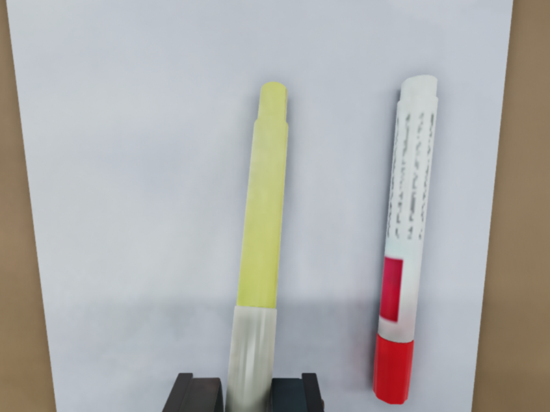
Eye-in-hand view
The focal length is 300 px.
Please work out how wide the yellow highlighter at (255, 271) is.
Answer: 1.4 centimetres
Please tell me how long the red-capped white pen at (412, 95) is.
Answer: 11.0 centimetres
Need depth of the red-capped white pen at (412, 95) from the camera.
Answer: 12.0 centimetres
